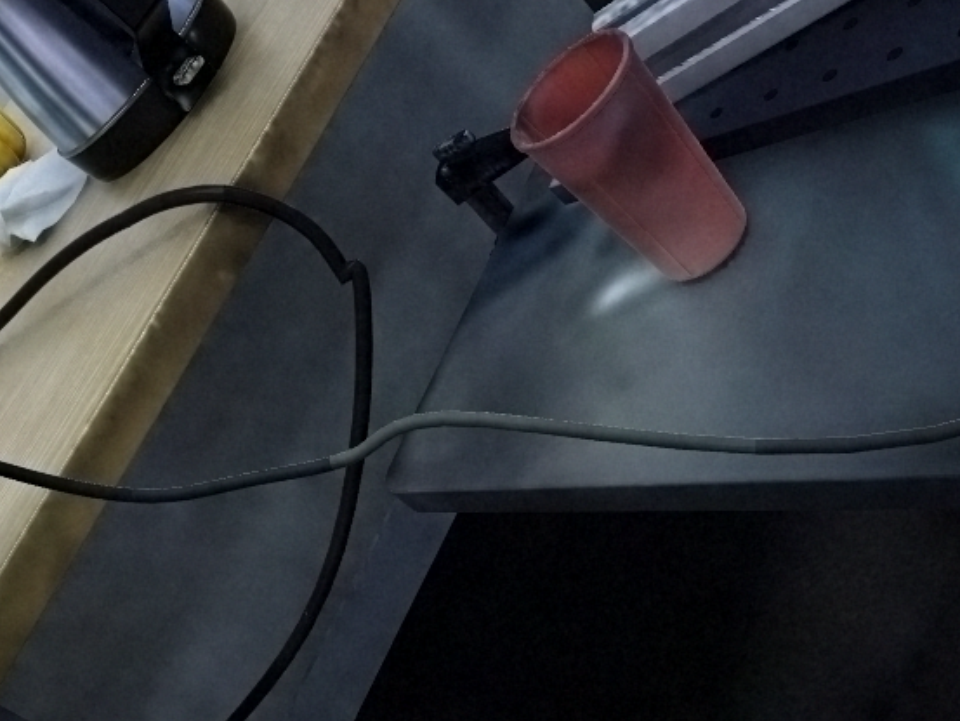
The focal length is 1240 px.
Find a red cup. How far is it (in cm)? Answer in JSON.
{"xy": [594, 113], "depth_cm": 41.7}
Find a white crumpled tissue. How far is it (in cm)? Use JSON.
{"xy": [30, 185], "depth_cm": 85.9}
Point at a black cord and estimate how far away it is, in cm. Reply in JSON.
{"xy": [320, 238], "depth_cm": 60.9}
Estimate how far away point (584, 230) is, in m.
0.554
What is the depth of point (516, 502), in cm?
50.3
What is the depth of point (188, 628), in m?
1.557
